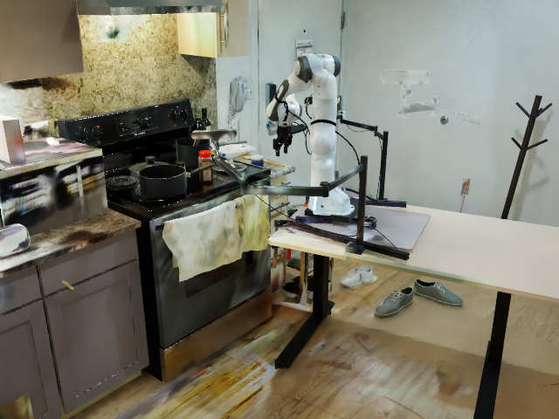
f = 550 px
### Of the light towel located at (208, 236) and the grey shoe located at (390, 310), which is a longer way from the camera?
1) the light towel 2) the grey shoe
2) the grey shoe

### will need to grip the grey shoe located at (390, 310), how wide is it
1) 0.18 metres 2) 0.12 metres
2) 0.12 metres

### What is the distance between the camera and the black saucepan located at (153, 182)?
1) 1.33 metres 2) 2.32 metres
2) 2.32 metres

